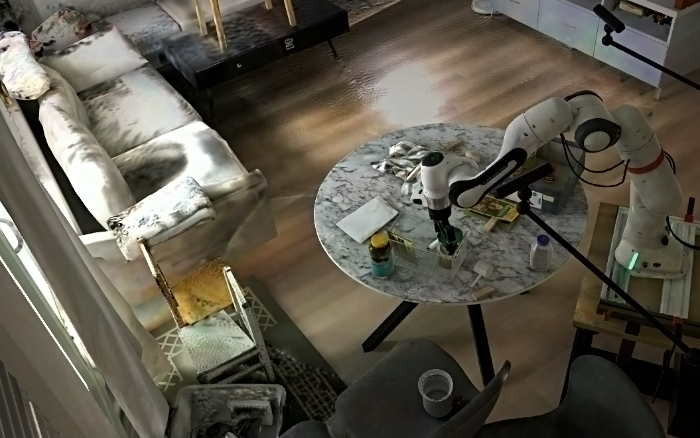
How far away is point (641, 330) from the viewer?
2048 millimetres

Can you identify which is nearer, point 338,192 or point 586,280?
point 586,280

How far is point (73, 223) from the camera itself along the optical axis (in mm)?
2849

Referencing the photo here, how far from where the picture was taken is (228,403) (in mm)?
2631

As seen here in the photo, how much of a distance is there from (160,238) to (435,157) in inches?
55.55

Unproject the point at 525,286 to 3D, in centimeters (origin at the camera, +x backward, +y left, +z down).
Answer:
(-218.7, -59.2, 22.7)

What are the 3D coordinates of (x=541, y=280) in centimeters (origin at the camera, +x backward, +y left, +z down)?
(-220.3, -64.9, 20.8)

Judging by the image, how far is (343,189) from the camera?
2661 millimetres

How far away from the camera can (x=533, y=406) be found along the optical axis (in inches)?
105.39

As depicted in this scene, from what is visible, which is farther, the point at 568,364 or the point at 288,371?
the point at 288,371

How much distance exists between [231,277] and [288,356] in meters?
0.544

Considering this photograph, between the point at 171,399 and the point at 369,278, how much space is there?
3.939 feet

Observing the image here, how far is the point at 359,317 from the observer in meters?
3.109

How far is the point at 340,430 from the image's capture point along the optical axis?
2678 mm

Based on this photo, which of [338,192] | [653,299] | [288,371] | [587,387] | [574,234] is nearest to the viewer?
[587,387]

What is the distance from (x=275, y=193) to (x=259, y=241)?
0.529m

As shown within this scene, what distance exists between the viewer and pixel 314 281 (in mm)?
3313

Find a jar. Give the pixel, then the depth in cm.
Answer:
(385, 264), 222.7 cm

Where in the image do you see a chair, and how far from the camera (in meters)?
(371,400), 2.253 meters
